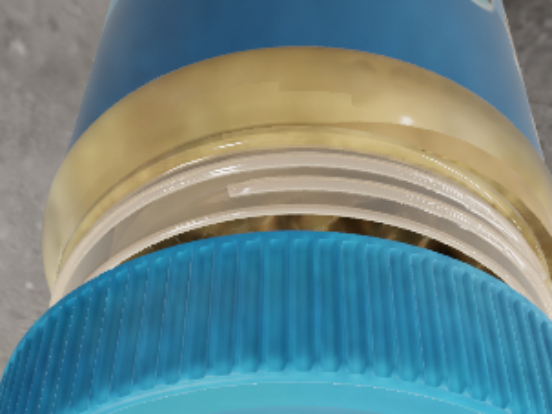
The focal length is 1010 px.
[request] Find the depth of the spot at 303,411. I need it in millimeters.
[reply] 92 mm
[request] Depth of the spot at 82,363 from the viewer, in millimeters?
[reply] 96 mm
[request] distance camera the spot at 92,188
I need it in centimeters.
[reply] 13.0 cm
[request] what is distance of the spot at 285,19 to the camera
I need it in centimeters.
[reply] 13.0 cm
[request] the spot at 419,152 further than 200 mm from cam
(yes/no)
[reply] no
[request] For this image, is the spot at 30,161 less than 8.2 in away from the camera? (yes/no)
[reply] no
